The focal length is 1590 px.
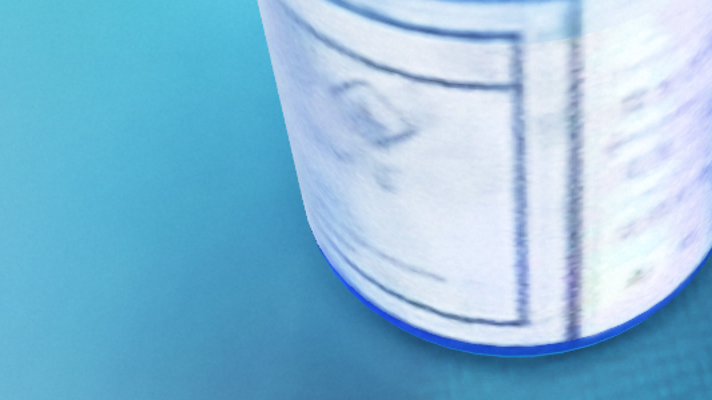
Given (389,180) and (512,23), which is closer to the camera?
(512,23)

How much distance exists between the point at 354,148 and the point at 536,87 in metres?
0.026

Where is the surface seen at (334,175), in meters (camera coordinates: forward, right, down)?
(0.178, -0.002, -0.003)

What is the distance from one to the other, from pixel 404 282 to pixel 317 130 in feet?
0.078

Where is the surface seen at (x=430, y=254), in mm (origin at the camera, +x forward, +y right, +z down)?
(179, 8, 6)

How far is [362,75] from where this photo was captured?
15.7 cm

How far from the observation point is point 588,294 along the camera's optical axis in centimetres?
18.3

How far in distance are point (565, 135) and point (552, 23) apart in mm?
17

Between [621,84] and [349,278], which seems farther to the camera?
[349,278]

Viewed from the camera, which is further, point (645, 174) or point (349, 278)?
point (349, 278)

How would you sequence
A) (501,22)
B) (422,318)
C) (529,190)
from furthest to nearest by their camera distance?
(422,318), (529,190), (501,22)

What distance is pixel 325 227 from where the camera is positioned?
19.3cm

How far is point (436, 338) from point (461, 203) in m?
0.031

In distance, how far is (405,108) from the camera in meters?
0.158

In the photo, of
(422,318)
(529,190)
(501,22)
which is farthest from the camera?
(422,318)

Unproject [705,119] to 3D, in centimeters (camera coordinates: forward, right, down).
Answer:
(16.9, 3.8, -0.9)

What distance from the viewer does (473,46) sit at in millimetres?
147

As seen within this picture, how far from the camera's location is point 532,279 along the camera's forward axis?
179 millimetres

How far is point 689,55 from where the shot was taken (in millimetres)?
157

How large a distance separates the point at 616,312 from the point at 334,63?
52mm

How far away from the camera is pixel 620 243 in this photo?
6.97 inches

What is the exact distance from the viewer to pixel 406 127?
161 millimetres

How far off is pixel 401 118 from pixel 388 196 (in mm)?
16
